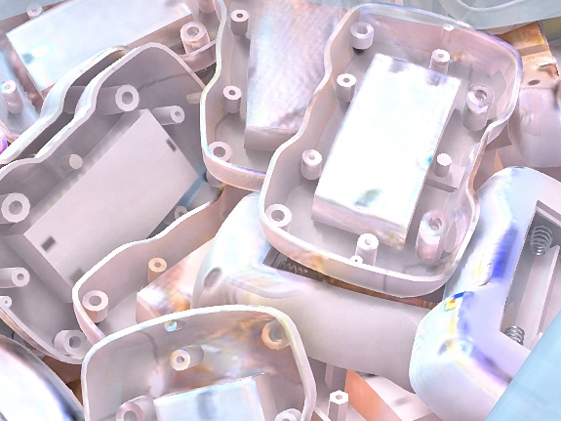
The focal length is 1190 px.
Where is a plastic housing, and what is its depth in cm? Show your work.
Location: (398, 128)
Edges: (303, 119), (474, 176)
Apparent span = √((474 - 303)² + (176 - 119)²) = 180 px
Real span ≈ 4.9 cm
Depth = focal length · real span / apparent span = 1190 · 4.9 / 180 = 32.4 cm
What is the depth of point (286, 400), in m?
0.291
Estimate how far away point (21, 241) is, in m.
0.320
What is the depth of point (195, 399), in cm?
28.3
